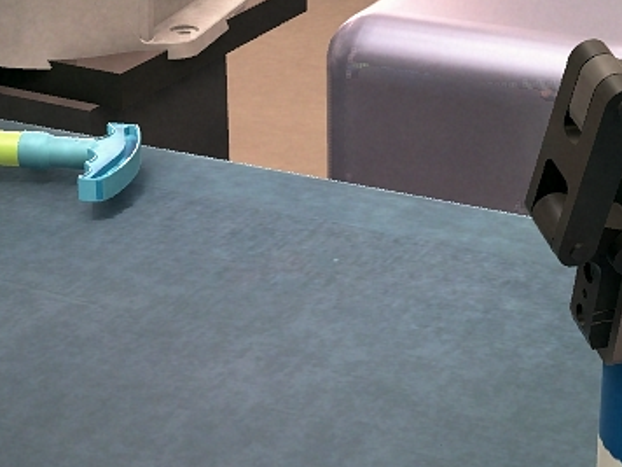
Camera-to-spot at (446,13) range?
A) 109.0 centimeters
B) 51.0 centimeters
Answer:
A) 109.0 centimeters
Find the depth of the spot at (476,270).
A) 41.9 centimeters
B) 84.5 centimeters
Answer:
B) 84.5 centimeters
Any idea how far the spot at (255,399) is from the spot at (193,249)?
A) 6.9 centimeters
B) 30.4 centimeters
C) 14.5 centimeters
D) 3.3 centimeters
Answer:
C) 14.5 centimeters
